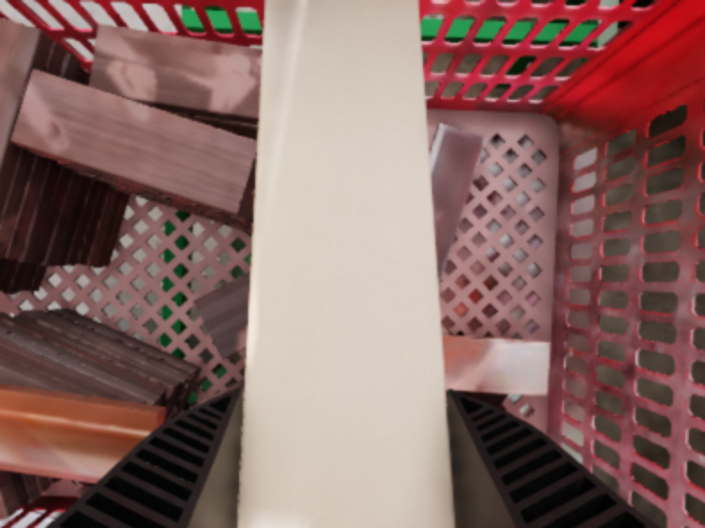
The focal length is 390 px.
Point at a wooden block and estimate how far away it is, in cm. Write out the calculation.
Location: (49, 423)
Opposite edges: (27, 474), (39, 389)
Size in pixels = sqrt((39 - 27)^2 + (474 - 389)^2) = 86 px
True size ≈ 5.0 cm
Distance = focal length * true size / size in pixels = 390 * 5.0 / 86 = 22.7 cm
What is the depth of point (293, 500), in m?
0.085
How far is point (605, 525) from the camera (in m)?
0.062
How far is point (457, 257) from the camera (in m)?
0.389
